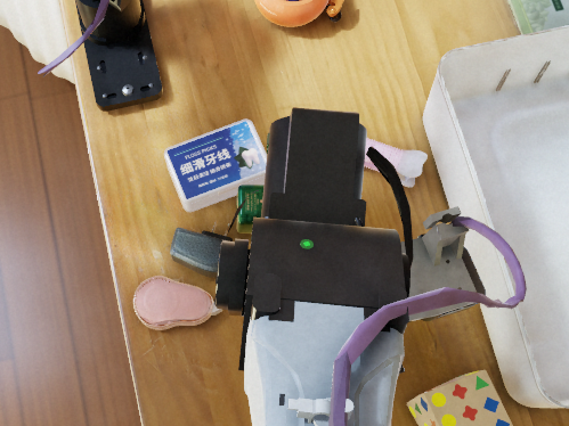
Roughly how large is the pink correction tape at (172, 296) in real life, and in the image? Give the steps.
Actual size: about 7.3 cm
Edge pixels: (133, 306), (210, 295)
Size in pixels = sqrt((210 - 133)^2 + (306 - 295)^2) = 78 px
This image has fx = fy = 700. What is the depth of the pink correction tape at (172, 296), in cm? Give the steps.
Depth = focal length * actual size / size in pixels = 700 * 7.3 / 78 = 65.5 cm
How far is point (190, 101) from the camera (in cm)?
71.9
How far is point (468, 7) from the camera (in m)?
0.72
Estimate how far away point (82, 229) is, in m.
1.49
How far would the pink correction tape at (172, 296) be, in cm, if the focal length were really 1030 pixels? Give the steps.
Depth = focal length * actual size / size in pixels = 1030 * 7.3 / 78 = 96.4 cm
